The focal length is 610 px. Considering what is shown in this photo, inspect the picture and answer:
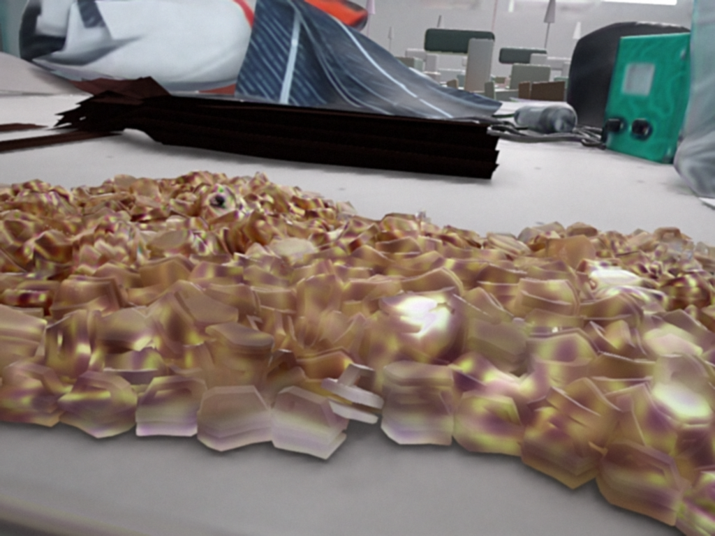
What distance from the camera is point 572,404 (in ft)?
0.319

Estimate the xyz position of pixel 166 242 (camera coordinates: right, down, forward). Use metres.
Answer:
(-0.047, -0.006, 0.149)

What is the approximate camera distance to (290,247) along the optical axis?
0.512 feet

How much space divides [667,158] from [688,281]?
0.405m

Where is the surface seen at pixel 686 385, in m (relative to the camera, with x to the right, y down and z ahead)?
(0.055, 0.020, 0.102)

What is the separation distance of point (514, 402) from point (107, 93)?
0.424 metres

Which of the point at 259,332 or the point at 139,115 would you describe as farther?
the point at 139,115

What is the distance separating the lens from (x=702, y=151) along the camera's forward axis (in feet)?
1.258

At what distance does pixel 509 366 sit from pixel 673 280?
6.0 centimetres

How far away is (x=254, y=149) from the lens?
1.277 feet

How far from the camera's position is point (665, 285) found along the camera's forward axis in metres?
0.145

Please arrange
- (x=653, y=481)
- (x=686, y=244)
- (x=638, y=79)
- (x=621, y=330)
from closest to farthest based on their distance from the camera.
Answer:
(x=653, y=481), (x=621, y=330), (x=686, y=244), (x=638, y=79)

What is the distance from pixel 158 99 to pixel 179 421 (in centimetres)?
36.5

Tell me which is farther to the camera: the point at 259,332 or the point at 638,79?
the point at 638,79

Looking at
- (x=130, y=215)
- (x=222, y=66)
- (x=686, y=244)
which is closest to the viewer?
(x=130, y=215)

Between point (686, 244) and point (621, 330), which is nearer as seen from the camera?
point (621, 330)

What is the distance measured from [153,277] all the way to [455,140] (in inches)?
10.55

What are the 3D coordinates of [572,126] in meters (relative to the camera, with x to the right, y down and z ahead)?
(0.225, -0.148, 0.638)

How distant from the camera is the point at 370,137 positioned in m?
0.365

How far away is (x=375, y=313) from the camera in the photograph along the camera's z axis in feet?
0.411

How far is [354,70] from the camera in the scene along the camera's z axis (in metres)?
0.858

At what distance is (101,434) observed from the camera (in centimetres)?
10.0
